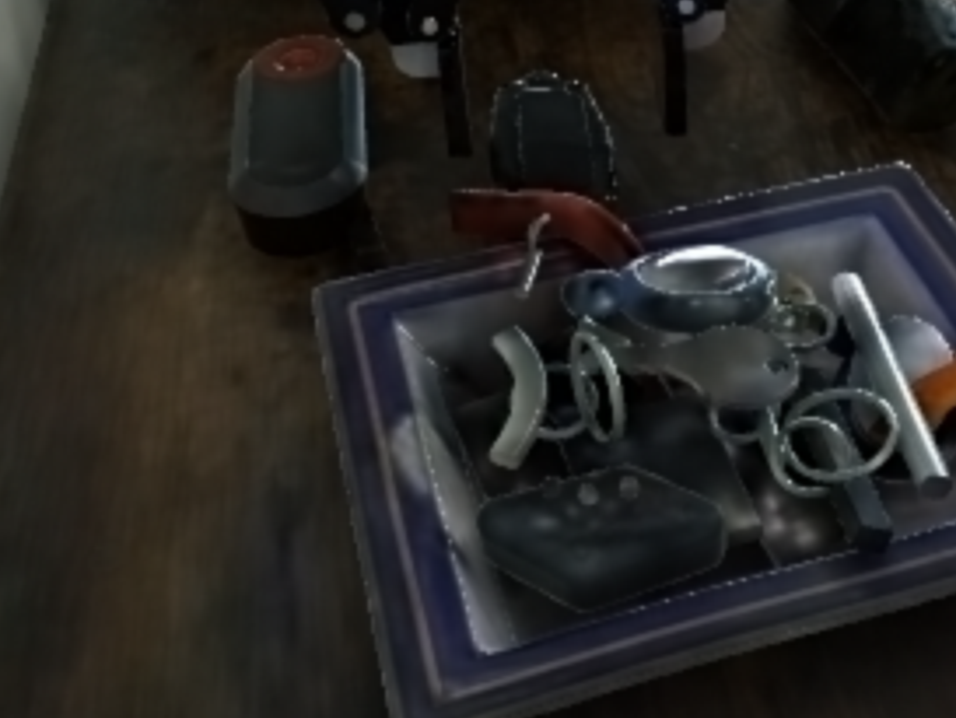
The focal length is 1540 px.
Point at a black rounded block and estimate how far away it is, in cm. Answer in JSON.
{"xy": [302, 85], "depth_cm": 47.5}
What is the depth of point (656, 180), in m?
0.47
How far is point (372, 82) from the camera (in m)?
0.52
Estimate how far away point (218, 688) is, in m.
0.32
